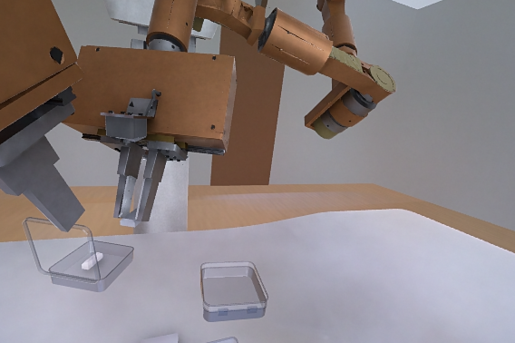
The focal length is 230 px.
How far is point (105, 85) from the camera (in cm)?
21.8
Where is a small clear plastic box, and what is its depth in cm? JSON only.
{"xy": [78, 245], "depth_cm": 17.7}
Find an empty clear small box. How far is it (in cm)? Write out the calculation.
Location: (247, 298)
Opposite edges: (201, 292), (265, 288)
Size in pixels = sqrt((265 - 201)^2 + (292 - 288)^2) = 64 px
True size ≈ 5.6 cm
Depth = focal length * true size / size in pixels = 230 * 5.6 / 64 = 20.1 cm
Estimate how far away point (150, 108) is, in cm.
20.4
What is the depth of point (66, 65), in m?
0.081
